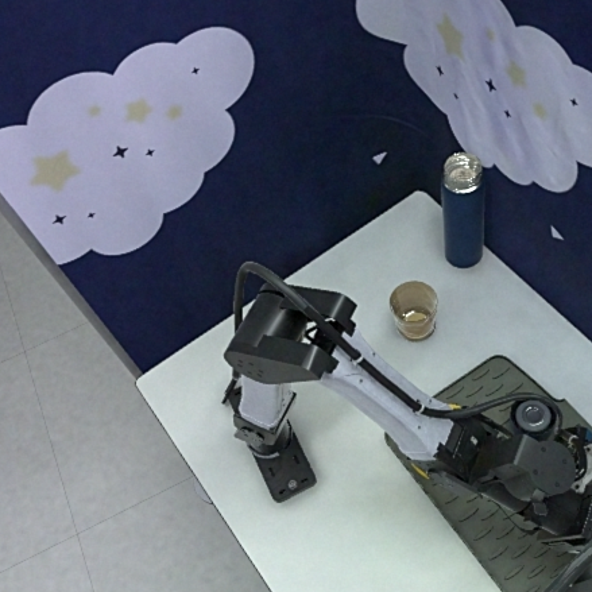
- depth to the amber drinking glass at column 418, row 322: 1153 mm
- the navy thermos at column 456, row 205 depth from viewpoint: 1142 mm
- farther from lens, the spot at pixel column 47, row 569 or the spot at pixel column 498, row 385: The spot at pixel column 47, row 569
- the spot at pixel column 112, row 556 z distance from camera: 1895 mm
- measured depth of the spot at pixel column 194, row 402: 1233 mm
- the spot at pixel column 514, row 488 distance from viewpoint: 811 mm
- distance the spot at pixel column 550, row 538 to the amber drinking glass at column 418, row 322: 387 mm
